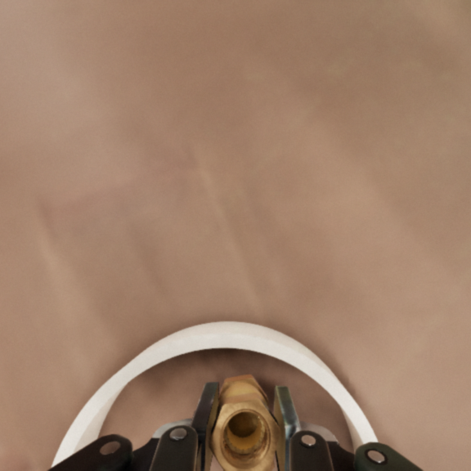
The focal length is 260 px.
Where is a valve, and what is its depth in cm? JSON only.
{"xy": [242, 430], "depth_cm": 11.0}
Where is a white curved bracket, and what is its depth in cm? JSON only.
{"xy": [263, 338], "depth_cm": 12.5}
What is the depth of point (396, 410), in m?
0.147
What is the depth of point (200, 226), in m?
0.157
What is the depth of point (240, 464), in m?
0.093
